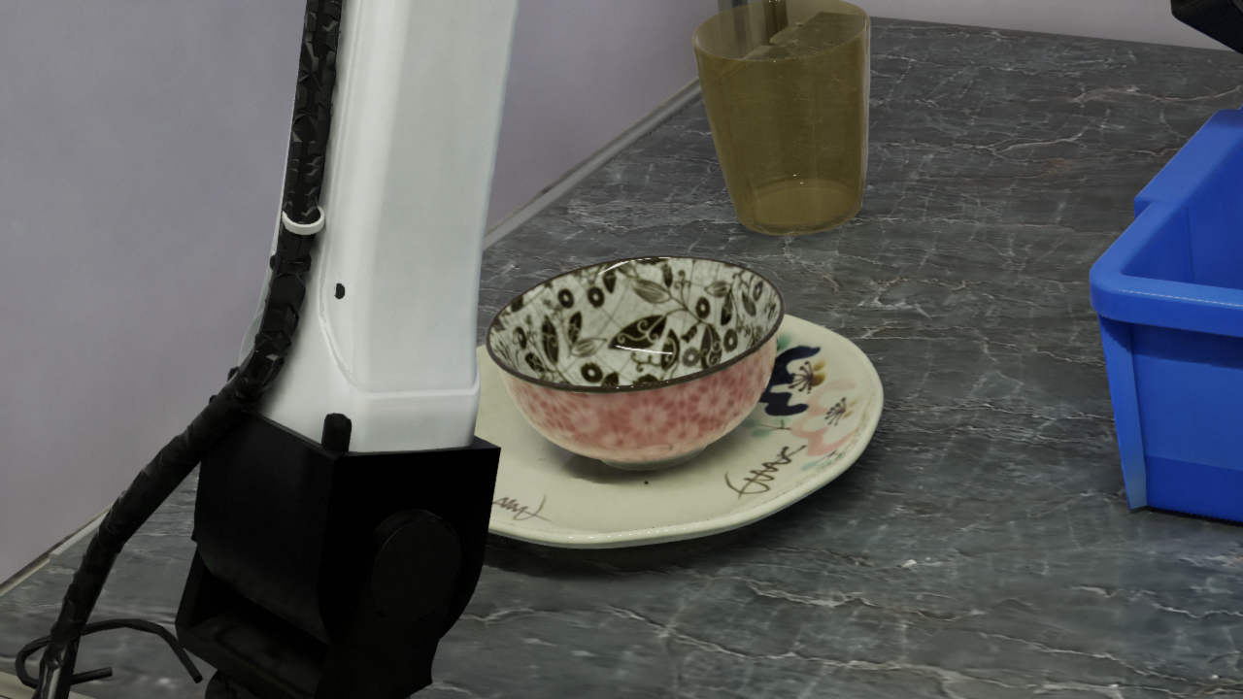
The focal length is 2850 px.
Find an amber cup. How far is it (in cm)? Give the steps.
Location: (790, 128)
Edges: (708, 117), (867, 117)
Size in the image = 867 − 708 = 159 px
Actual size ≈ 7.4 cm
Depth = focal length × actual size / size in the image = 2850 × 7.4 / 159 = 132.6 cm
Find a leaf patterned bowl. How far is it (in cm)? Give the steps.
Location: (564, 365)
Edges: (495, 363), (773, 363)
Size in the image = 773 − 495 = 278 px
Actual size ≈ 10.7 cm
Depth = focal length × actual size / size in the image = 2850 × 10.7 / 278 = 109.7 cm
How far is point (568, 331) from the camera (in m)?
1.160
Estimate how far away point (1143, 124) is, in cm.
139.7
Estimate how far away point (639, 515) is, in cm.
108.7
